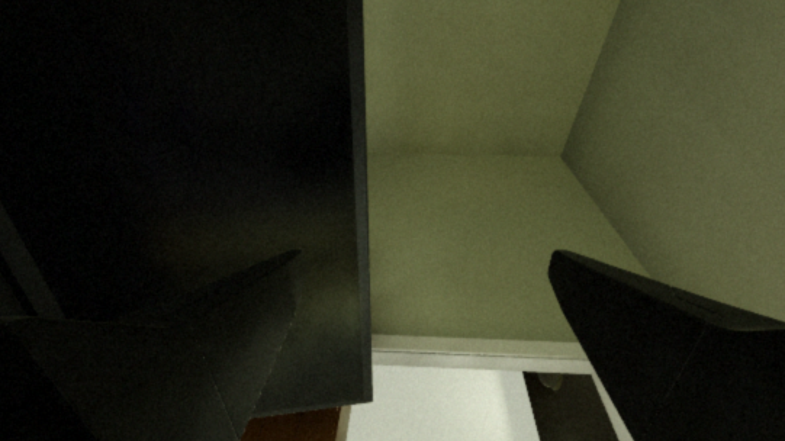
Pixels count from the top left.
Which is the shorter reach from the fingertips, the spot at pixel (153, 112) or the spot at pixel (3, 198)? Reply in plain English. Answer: It would be the spot at pixel (153, 112).
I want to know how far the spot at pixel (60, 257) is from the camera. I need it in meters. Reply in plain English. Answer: The camera is 0.194 m from the spot at pixel (60, 257).
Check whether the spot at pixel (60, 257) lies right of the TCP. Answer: no
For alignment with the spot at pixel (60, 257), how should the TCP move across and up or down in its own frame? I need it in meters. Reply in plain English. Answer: To center the spot at pixel (60, 257) on the tool axis, the gripper moves 0.229 m left and 0.038 m down.
